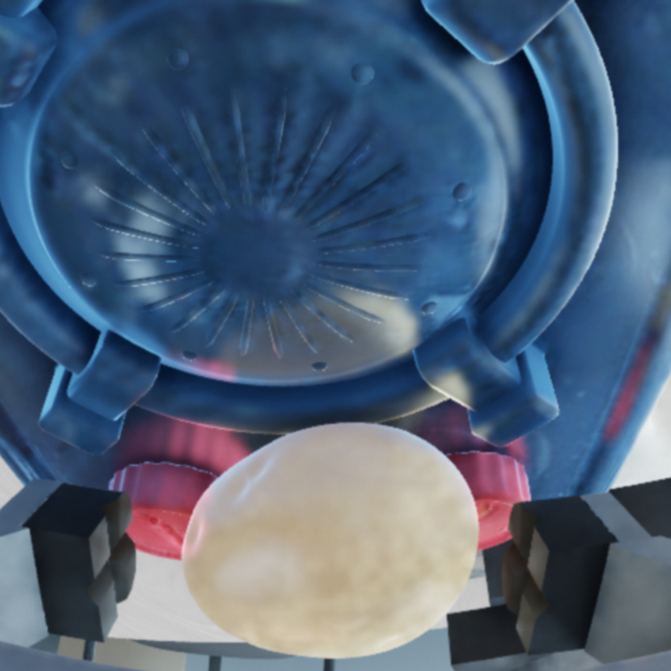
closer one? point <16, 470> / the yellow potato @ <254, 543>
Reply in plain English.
The yellow potato @ <254, 543>, it seems.

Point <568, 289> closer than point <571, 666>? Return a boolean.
true

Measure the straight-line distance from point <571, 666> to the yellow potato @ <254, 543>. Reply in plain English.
Roughly 17.5 centimetres in a straight line.

